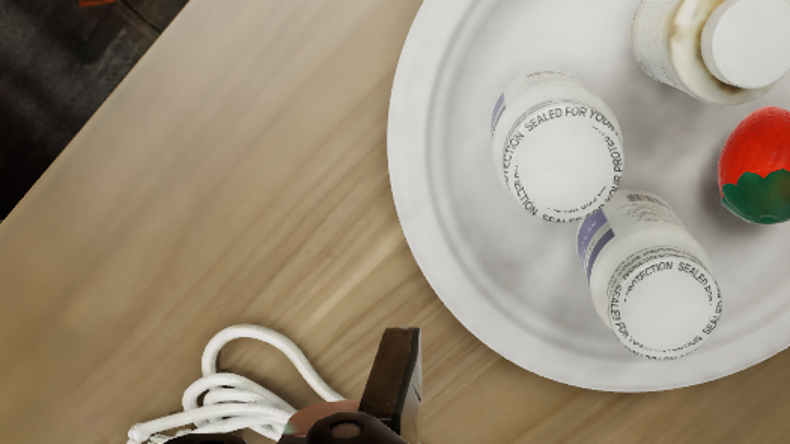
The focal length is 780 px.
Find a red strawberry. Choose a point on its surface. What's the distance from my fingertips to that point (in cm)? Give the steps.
Where the fingertips would meet: at (617, 347), depth ≈ 17.3 cm
Red strawberry: at (774, 158), depth ≈ 29.4 cm
Forward = object depth − fingertip depth = 29.4 − 17.3 = 12.1 cm
Right of the fingertips ≈ 7.9 cm
Down from the fingertips ≈ -6.2 cm
Straight-line distance = √(forward² + right² + down²) = √(12.1² + 7.9² + (-6.2)²) = 15.7 cm
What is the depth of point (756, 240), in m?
0.350
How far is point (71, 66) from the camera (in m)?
1.338
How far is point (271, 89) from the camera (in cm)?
32.6
